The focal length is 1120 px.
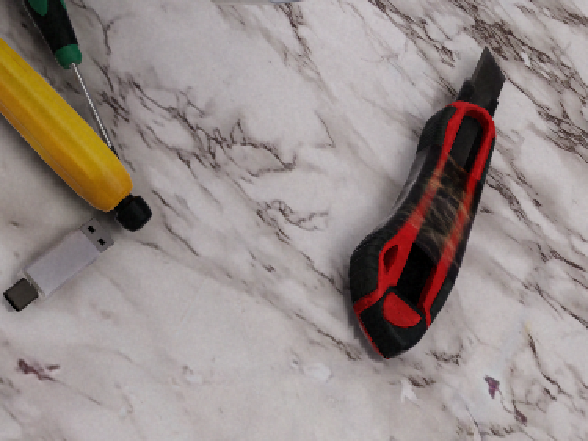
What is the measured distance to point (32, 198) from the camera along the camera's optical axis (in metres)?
0.390

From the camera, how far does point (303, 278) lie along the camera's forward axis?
444 millimetres

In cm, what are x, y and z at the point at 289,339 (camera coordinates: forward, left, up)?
(42.7, 0.2, -4.4)

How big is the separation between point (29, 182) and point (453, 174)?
0.191 m

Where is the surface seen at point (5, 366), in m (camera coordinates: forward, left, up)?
(0.358, 0.092, -0.047)

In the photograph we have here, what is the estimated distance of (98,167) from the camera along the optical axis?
0.387 m

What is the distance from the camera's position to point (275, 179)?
45.9 cm

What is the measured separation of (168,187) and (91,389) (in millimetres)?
89

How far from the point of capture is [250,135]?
462 mm

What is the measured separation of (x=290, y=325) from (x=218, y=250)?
0.129 feet

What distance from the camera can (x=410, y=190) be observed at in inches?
18.83

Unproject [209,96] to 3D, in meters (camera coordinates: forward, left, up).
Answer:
(0.459, 0.035, 0.051)

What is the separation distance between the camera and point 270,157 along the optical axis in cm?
46.3

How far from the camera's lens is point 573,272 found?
0.538 m

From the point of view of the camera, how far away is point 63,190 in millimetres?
399
